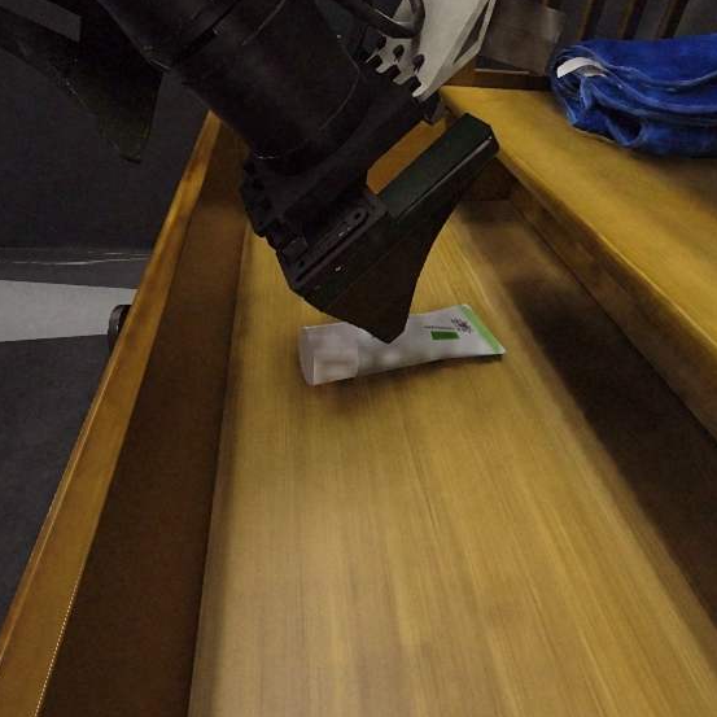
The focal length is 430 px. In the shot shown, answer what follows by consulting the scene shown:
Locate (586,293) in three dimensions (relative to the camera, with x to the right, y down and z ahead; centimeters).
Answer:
(21.8, -6.2, 38.2)

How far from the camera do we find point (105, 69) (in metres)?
0.298

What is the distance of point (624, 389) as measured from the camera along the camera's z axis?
304mm

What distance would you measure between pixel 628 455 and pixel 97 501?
279 millimetres

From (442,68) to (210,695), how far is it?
260mm

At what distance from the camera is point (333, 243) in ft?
0.558

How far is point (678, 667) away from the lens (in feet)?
0.644

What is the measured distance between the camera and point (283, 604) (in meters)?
0.218

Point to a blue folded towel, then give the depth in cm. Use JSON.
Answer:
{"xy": [681, 79], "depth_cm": 28.6}

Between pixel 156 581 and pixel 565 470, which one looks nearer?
pixel 156 581

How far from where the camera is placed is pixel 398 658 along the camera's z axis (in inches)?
7.99

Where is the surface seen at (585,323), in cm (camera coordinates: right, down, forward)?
(19.8, -3.1, 35.3)

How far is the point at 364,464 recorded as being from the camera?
10.42 inches

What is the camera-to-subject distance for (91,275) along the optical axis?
4.063 ft

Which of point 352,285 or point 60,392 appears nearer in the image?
point 352,285

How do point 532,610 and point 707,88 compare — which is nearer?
point 532,610

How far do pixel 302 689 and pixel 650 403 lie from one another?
0.885 ft

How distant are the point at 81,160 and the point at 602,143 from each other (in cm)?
126.0
